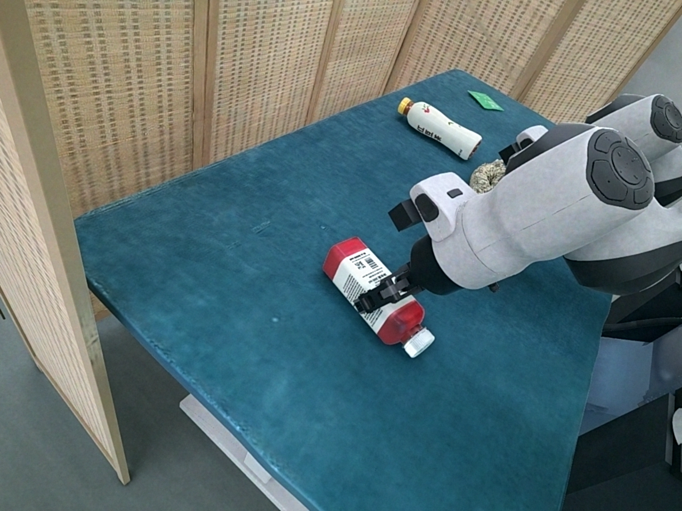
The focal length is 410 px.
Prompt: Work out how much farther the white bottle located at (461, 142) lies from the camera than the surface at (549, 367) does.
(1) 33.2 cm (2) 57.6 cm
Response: 1

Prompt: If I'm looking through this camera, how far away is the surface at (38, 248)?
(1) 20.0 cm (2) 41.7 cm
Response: 2

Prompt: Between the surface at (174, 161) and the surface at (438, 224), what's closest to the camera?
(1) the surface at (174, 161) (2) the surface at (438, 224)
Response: 2

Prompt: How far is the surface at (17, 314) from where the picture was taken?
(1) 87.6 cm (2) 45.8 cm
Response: 1

